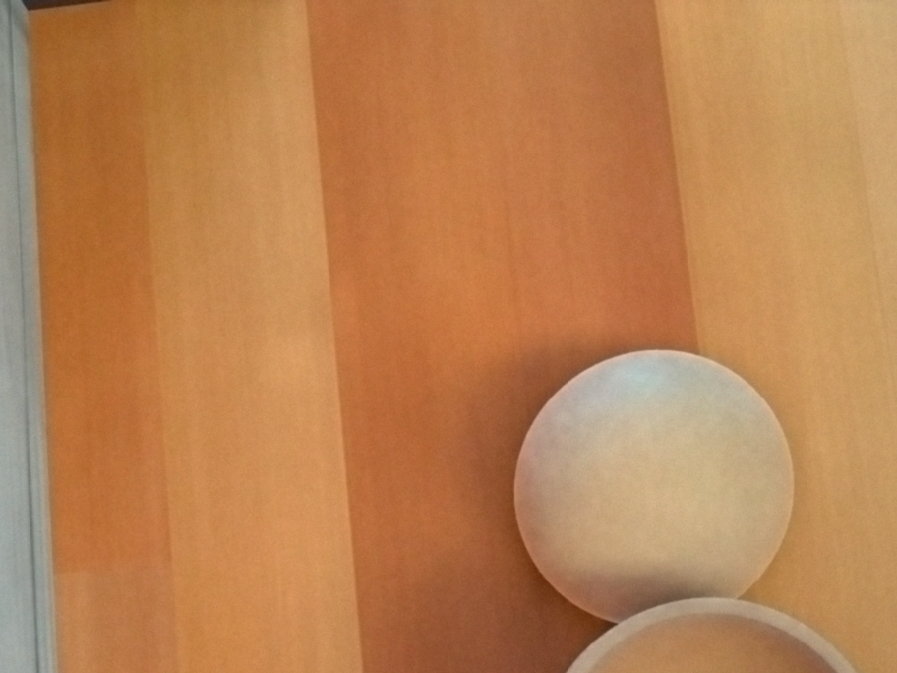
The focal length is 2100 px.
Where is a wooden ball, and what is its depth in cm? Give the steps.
Position in the image: (606, 493)
Edges: (515, 511), (789, 453)
Span in the image = √((789 - 515)² + (511 - 453)²) = 280 px
Real span ≈ 4.1 cm
Distance from the camera = focal length × real span / span in the image = 2100 × 4.1 / 280 = 30.8 cm
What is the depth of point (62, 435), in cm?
35.0
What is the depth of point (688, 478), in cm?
29.7
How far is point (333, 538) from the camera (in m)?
0.34
